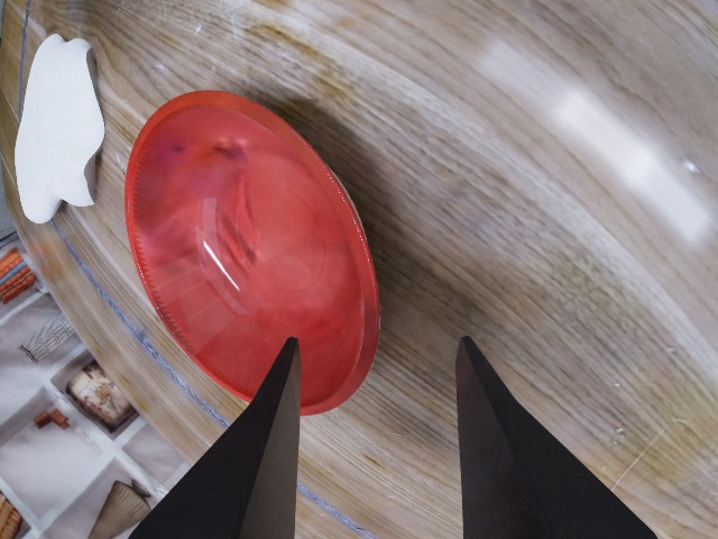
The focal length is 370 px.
Prompt: Quick one: point [137, 327] or the red bowl at [199, 177], which is farther out from the camera? Use a full sentence.
Response: When the red bowl at [199, 177] and point [137, 327] are compared by camera distance, the farther is point [137, 327].

Prompt: Camera-to-point [433, 486] range in m? Use a full sentence.
Response: Looking through the camera, point [433, 486] is about 0.236 meters away.

Prompt: What's the depth of the white cloth at [44, 167] in this frame in m? Use a full sentence.
Response: The range from the camera to the white cloth at [44, 167] is 0.277 meters.

Prompt: what is distance of point [663, 467] to the camera
(in m) Use a full sentence.
Response: The estimated depth of point [663, 467] from the camera is 0.143 meters.

Prompt: I'd like the distance from the camera to point [293, 15]. (in m) Use a full sentence.
Response: The distance between the lens and point [293, 15] is 0.145 meters.

Prompt: distance from camera to point [456, 528] in m? Use a full sentence.
Response: The distance between the camera and point [456, 528] comes out to 0.249 meters.

